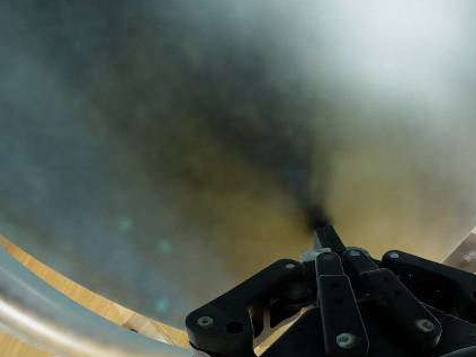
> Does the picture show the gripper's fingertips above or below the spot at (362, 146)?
below
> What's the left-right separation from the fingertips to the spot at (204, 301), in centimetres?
left 8.7 centimetres
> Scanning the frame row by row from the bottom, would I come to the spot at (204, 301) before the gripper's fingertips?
yes
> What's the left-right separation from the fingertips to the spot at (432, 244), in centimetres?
right 17.5 centimetres
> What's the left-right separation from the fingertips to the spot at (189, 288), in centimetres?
left 9.0 centimetres
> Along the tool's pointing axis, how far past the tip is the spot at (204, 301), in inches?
1.3 inches
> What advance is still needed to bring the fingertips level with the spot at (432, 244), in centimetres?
12.0 centimetres
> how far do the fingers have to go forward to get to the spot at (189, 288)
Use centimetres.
1.0 centimetres
